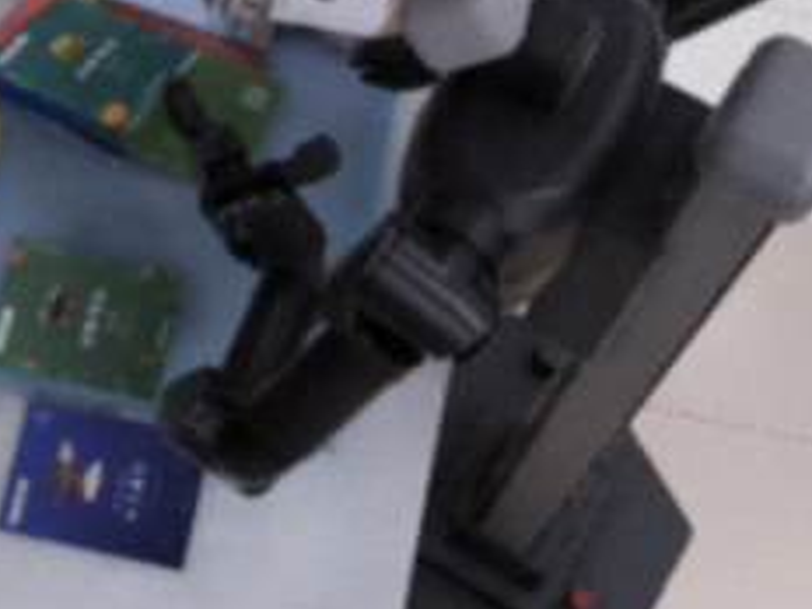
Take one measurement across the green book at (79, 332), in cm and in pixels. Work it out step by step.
True span ~ 16.4 cm
Opposite edges: (68, 381), (97, 256)
Span in the image = sqrt((97 - 68)**2 + (381 - 256)**2) = 128 px
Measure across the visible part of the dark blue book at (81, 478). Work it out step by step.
True span ~ 21.9 cm
Opposite edges: (14, 463), (195, 504)
Span in the image = sqrt((195 - 14)**2 + (504 - 463)**2) = 186 px
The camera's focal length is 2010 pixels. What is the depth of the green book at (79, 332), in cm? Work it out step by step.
Distance from the camera = focal length * true span / span in the image = 2010 * 16.4 / 128 = 257.5 cm
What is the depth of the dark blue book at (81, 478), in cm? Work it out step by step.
Distance from the camera = focal length * true span / span in the image = 2010 * 21.9 / 186 = 236.7 cm
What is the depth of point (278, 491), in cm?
238.5
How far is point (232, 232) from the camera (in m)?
2.29
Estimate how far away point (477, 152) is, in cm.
187.8
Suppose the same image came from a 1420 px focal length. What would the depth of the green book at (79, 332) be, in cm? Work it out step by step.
Distance from the camera = focal length * true span / span in the image = 1420 * 16.4 / 128 = 181.9 cm
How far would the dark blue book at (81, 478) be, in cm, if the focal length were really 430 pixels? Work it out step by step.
Distance from the camera = focal length * true span / span in the image = 430 * 21.9 / 186 = 50.6 cm
